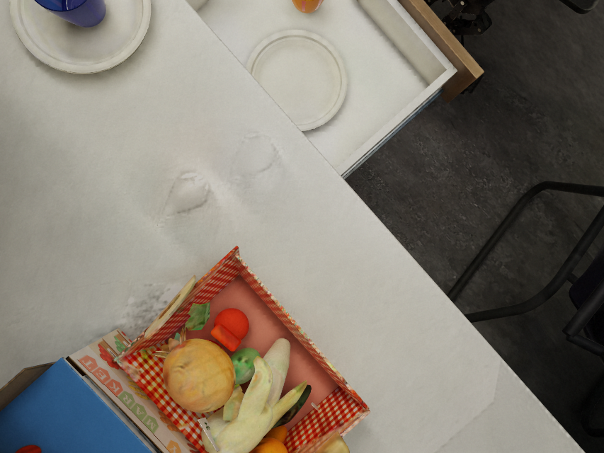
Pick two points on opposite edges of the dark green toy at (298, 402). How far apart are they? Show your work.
Real size ≈ 6.4 cm
Opposite edges: (280, 425), (311, 387)
Size in the image = √((311 - 280)² + (425 - 387)²) = 49 px
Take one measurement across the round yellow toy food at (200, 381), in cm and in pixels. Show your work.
Real size ≈ 10.3 cm
Opposite edges: (181, 330), (212, 411)
Size in the image = √((212 - 181)² + (411 - 330)²) = 87 px
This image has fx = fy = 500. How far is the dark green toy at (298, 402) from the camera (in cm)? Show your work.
Depth = focal length × real size / size in the image = 500 × 6.4 / 49 = 65.3 cm
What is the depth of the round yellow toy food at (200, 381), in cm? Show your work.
Depth = focal length × real size / size in the image = 500 × 10.3 / 87 = 59.2 cm
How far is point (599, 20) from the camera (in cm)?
171.0
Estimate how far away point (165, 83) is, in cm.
69.9
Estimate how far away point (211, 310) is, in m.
0.696
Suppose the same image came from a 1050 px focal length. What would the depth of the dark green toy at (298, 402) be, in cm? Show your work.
Depth = focal length × real size / size in the image = 1050 × 6.4 / 49 = 137.1 cm
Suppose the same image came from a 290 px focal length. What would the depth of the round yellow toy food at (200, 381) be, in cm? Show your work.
Depth = focal length × real size / size in the image = 290 × 10.3 / 87 = 34.3 cm
